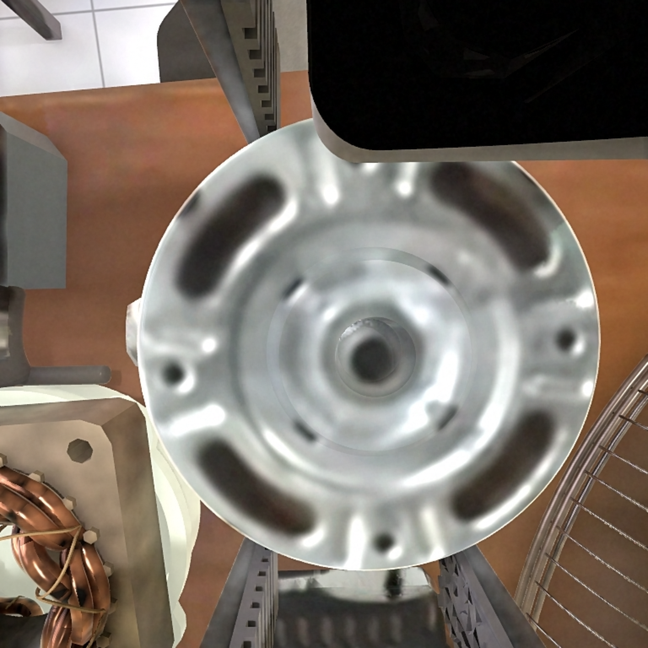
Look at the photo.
straight-line distance the silver motor end plate at 399,320 to the metal fan guard at 633,376 - 134 millimeters.
camera distance the metal fan guard at 633,376 minus the silver motor end plate at 399,320 - 76 millimeters.
the surface at 537,62 observed depth - 28 millimeters.
distance from camera to the surface at 470,163 - 75 millimeters.
depth margin the surface at 170,73 over the surface at 416,212 - 709 millimeters.
the surface at 135,544 depth beyond the surface at 247,148 - 34 millimeters.
